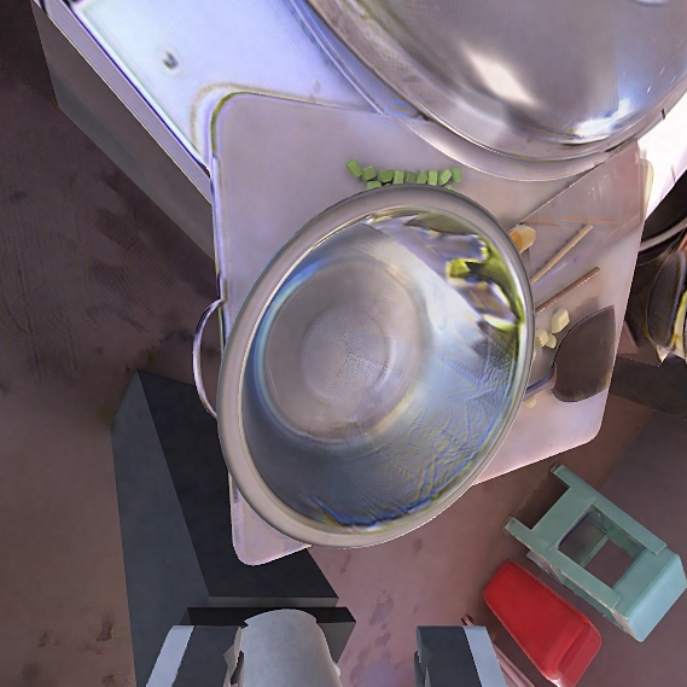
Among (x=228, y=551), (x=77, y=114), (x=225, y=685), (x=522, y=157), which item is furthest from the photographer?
(x=77, y=114)

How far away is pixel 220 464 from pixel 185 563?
0.211 meters

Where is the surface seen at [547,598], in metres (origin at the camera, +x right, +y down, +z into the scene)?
(0.777, 0.971, 1.622)

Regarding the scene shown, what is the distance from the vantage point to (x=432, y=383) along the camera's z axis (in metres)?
0.376

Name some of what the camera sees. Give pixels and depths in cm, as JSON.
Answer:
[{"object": "red tapered block", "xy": [524, 616], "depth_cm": 162.1}, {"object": "metal spatula", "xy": [572, 380], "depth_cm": 50.6}, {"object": "cutting board", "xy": [290, 166], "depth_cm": 28.2}, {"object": "green plastic stool", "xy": [552, 534], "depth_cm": 162.6}]

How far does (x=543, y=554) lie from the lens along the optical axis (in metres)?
1.595

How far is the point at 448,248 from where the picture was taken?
1.000 feet

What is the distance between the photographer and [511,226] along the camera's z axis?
0.398 metres

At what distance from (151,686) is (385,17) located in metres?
0.332

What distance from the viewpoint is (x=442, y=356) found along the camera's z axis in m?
0.372

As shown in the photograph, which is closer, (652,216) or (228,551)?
(228,551)

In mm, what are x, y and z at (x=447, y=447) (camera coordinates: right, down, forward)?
(85, 85, 350)

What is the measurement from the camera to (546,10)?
28.8 cm

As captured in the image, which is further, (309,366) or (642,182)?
(642,182)

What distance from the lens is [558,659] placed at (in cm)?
150.1

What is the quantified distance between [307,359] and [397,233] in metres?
0.112

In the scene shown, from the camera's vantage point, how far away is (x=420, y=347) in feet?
1.226

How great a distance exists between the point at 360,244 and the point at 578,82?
0.691 feet
